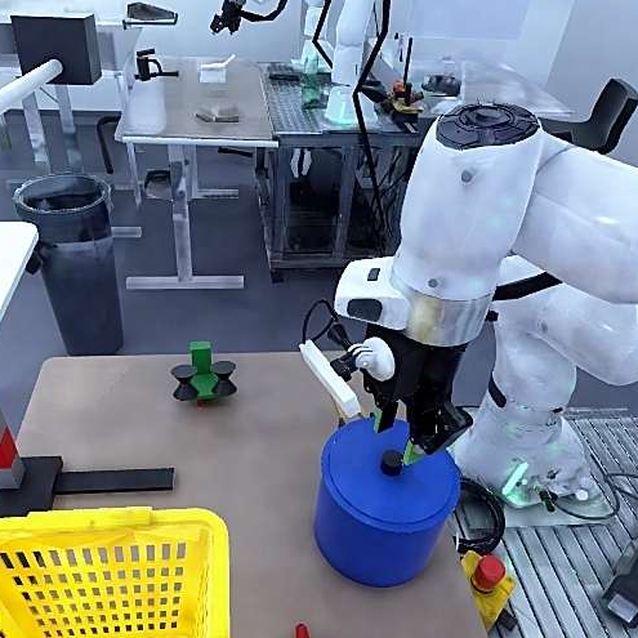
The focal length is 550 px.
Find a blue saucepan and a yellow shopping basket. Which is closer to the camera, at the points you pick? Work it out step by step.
Blue saucepan: at (348, 548), depth ≈ 64.0 cm
Yellow shopping basket: at (193, 526), depth ≈ 51.8 cm
Comparison: 51.8 < 64.0
Closer: yellow shopping basket
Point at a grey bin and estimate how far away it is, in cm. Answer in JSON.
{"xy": [84, 219], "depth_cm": 183.2}
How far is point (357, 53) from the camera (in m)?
2.14
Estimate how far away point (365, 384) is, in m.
0.61
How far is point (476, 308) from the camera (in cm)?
44.7
